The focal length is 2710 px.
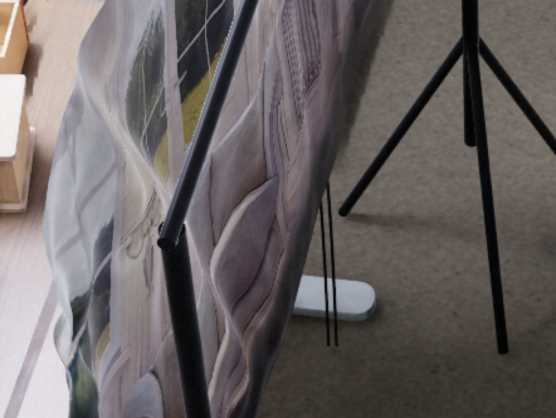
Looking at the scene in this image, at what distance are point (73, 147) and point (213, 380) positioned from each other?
0.696m

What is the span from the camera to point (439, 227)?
4.702m

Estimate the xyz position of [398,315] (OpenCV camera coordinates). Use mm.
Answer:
(203, 179, 4577)

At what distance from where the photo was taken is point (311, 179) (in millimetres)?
3655

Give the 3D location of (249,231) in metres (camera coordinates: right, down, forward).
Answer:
(-0.036, 0.028, 3.407)

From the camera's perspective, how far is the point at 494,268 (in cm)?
443.1

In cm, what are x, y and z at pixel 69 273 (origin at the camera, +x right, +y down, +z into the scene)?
(-19.3, 6.0, 251.7)

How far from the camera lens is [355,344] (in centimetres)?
454.1

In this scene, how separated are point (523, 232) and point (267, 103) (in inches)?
54.81

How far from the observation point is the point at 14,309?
11.489ft

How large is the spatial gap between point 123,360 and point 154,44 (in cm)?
33.9

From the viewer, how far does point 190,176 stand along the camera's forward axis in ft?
8.314

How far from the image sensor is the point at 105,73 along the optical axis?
2.679 meters

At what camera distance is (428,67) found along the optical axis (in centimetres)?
496.2

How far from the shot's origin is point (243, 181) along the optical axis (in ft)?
10.961
